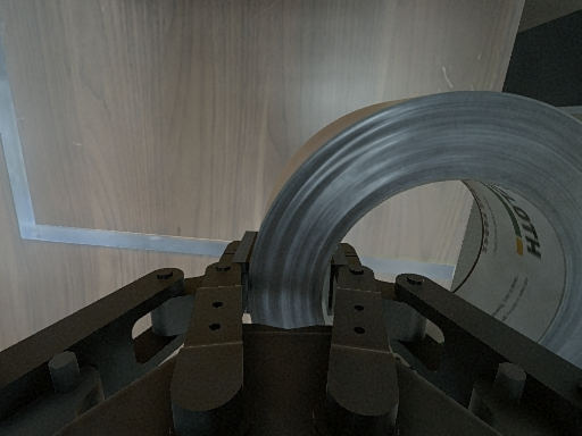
Report the depth value at the spot at (x=467, y=404).
[A] 8 centimetres [B] 16 centimetres
A
distance the spot at (x=467, y=404) and the spot at (x=125, y=8)
[A] 78 centimetres [B] 16 centimetres [C] 36 centimetres
C
Is the distance from the camera to the spot at (x=125, y=8) smaller than the distance from the camera to the spot at (x=22, y=249)?
[A] Yes [B] No
A
Estimate the camera's range to the spot at (x=218, y=178).
[A] 11 centimetres [B] 19 centimetres [C] 32 centimetres [D] 6 centimetres
C
Estimate the camera's range to the spot at (x=575, y=35).
[A] 33 centimetres [B] 49 centimetres
B
Is the spot at (x=490, y=259) more in the foreground than the spot at (x=313, y=109)?
[A] No [B] Yes
B
Between the spot at (x=490, y=259) and the spot at (x=218, y=178), what's the distance?
[A] 51 centimetres [B] 25 centimetres
B
